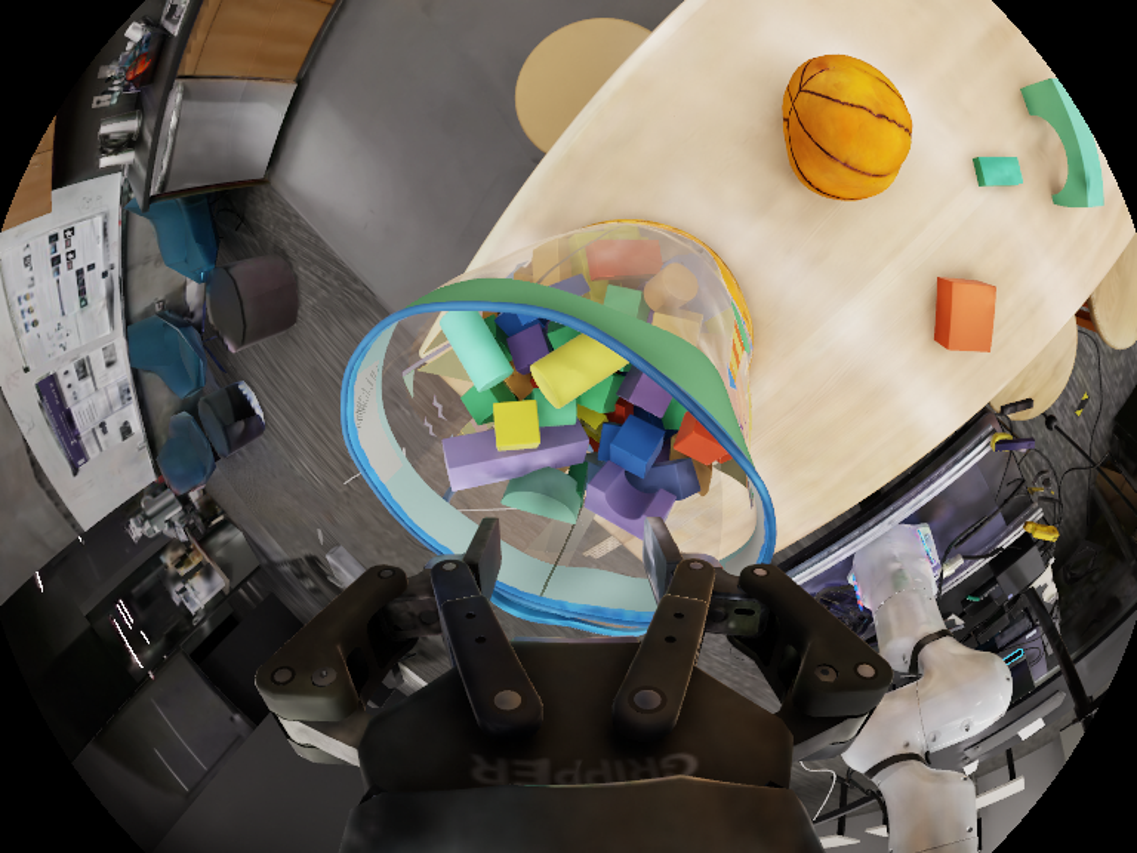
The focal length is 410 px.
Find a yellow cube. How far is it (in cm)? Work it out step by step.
Location: (514, 430)
Opposite edges: (514, 401), (518, 448)
Span in the image = sqrt((518 - 514)^2 + (448 - 401)^2) = 47 px
Real span ≈ 3.9 cm
Distance = focal length * real span / span in the image = 410 * 3.9 / 47 = 34.0 cm
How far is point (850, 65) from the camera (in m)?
0.182
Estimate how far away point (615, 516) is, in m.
0.365
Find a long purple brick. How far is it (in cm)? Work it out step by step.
Location: (468, 450)
Opposite edges: (445, 465), (587, 437)
Span in the image = sqrt((587 - 445)^2 + (465 - 437)^2) = 145 px
Real span ≈ 13.3 cm
Distance = focal length * real span / span in the image = 410 * 13.3 / 145 = 37.6 cm
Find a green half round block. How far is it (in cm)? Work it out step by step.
Location: (560, 490)
Opposite edges: (537, 515), (550, 466)
Span in the image = sqrt((550 - 537)^2 + (515 - 466)^2) = 51 px
Real span ≈ 4.9 cm
Distance = focal length * real span / span in the image = 410 * 4.9 / 51 = 39.4 cm
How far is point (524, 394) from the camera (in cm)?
41.9
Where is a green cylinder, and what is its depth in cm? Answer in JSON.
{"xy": [478, 356], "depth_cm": 33.9}
